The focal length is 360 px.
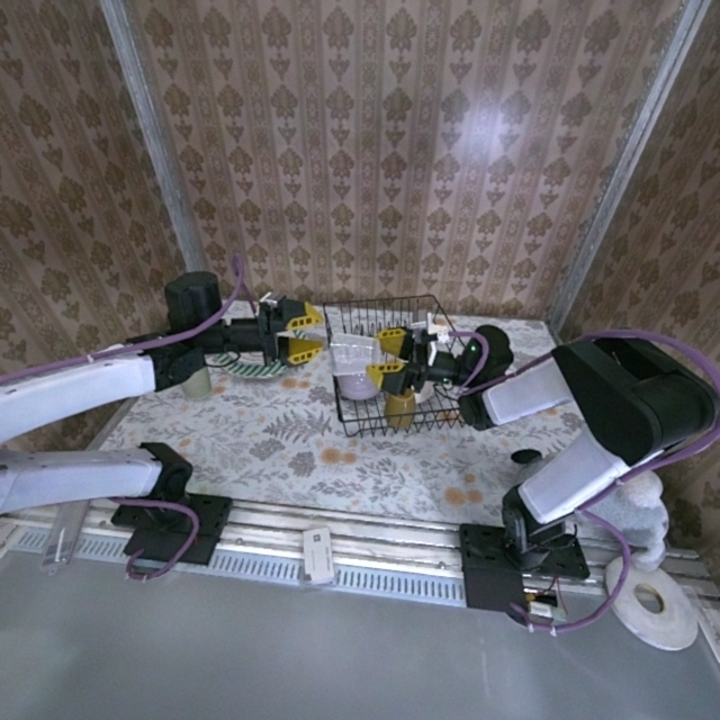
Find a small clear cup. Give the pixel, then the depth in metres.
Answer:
(362, 348), 0.594 metres

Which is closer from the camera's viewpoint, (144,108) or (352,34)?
(352,34)

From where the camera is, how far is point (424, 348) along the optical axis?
0.612 m

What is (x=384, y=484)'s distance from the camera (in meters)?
0.713

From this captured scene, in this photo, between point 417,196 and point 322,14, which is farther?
point 417,196

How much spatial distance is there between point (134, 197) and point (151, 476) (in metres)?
0.765

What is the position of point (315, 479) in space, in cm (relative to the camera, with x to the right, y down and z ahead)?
(-9.0, 24.2, 71.9)

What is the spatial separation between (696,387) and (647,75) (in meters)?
0.856

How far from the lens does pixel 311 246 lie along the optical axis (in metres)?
1.130

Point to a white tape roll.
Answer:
[659,633]

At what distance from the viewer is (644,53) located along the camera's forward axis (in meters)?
0.759

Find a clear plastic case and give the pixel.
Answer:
[60, 539]

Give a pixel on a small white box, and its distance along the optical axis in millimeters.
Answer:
(321, 545), 604 millimeters

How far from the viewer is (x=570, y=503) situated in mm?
443

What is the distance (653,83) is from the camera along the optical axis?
76.6 cm

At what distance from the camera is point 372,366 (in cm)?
59.0

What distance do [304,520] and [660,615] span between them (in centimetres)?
57.8

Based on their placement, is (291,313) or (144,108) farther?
(144,108)

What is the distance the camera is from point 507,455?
769 millimetres

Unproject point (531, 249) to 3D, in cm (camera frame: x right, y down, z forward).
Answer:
(51.1, -33.0, 105.9)

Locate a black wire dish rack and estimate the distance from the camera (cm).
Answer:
(347, 421), 68.2 cm

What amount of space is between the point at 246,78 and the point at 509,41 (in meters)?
0.606
